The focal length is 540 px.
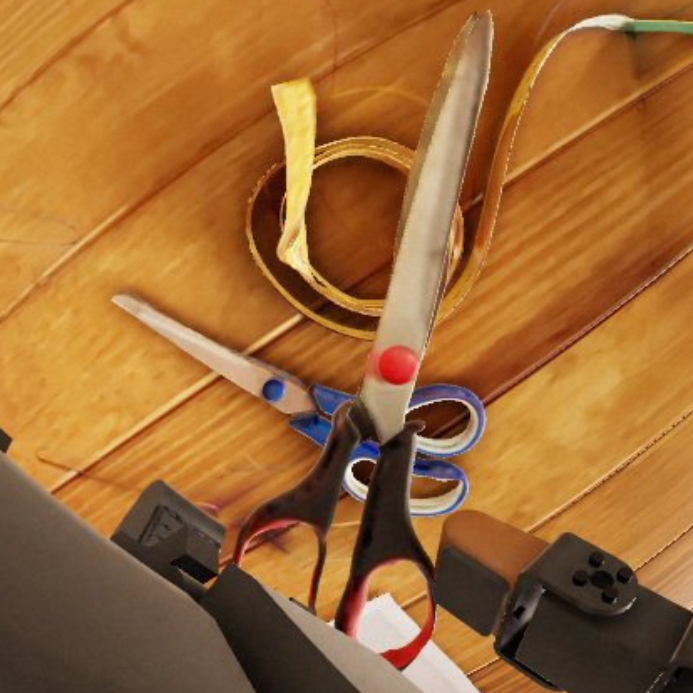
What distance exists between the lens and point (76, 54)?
0.21 metres

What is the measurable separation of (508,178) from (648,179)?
0.09 metres

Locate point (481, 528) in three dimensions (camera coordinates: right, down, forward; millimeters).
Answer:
(36, 49, 136)

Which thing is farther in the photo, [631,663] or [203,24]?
[203,24]

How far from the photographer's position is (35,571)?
0.02 meters

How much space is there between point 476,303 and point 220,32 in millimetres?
182

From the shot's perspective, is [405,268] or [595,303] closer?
[405,268]

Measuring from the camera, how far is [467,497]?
28.9cm

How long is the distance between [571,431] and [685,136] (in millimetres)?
182

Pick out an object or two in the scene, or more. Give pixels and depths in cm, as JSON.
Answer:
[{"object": "blue handled scissors", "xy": [310, 424], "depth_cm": 25.8}, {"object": "coiled measuring tape", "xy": [300, 119], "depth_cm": 20.1}]

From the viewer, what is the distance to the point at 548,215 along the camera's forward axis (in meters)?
0.25

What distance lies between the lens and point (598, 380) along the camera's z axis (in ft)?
0.91

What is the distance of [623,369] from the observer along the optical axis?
27.8cm

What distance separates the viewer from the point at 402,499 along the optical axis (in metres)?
0.14

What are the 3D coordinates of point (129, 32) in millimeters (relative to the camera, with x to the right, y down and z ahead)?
(-104, -151, 214)

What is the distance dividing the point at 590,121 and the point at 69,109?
263 millimetres

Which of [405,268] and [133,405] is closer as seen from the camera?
[405,268]

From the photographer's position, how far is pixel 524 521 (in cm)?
29.7
